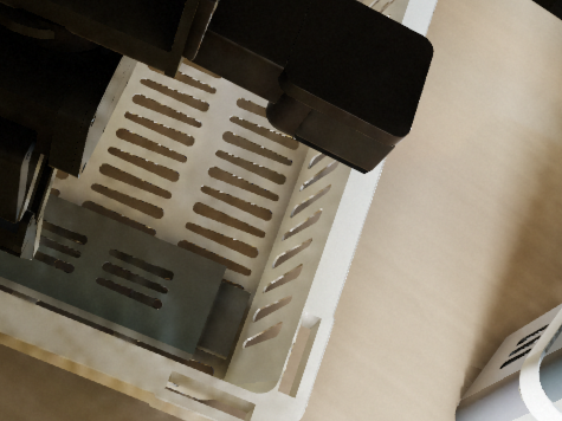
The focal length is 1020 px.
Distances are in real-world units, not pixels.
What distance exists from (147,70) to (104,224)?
108 mm

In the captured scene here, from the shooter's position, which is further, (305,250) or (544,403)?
(305,250)

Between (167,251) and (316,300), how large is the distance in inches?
3.89

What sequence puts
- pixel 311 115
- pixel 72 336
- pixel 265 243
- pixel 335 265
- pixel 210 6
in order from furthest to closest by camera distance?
pixel 265 243
pixel 335 265
pixel 72 336
pixel 311 115
pixel 210 6

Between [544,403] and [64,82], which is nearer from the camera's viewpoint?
[64,82]

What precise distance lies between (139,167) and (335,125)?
0.253 m

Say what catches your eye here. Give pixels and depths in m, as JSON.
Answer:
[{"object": "white basket", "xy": [253, 373], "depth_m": 0.502}]

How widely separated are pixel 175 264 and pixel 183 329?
3.6cm

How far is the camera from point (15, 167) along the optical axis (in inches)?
14.41

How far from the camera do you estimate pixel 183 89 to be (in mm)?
600

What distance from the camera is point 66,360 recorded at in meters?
0.447

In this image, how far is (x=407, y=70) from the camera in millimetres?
348

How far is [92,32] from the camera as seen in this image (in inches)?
13.27

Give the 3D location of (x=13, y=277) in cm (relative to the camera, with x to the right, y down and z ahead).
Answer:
(-13.6, 3.4, 51.8)

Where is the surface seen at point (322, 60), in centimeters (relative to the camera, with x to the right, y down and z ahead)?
(1.4, -4.9, 33.6)

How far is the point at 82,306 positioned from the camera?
1.709ft

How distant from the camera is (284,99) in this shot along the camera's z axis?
1.119 feet

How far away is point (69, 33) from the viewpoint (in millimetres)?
342
